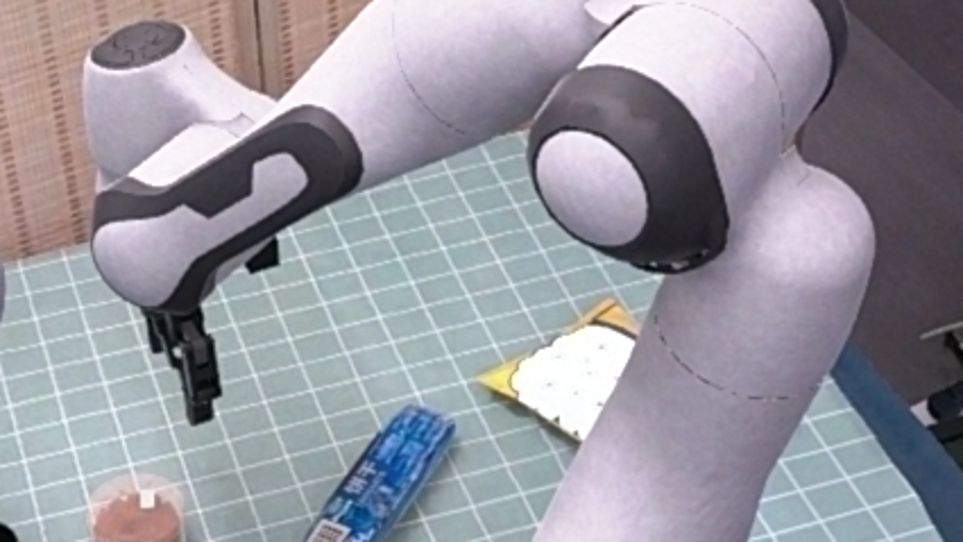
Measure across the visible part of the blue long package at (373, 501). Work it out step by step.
True size: about 6.2 cm
Edges: (342, 479), (400, 519)
Size in the image = sqrt((400 - 342)^2 + (519 - 479)^2) = 70 px
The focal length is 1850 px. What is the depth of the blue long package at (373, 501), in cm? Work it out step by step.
Distance from the camera = focal length * true size / size in the image = 1850 * 6.2 / 70 = 163.9 cm
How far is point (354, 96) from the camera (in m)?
1.084
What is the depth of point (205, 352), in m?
1.416
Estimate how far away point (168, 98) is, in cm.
127.0
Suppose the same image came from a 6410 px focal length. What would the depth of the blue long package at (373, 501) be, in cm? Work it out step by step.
Distance from the camera = focal length * true size / size in the image = 6410 * 6.2 / 70 = 567.7 cm
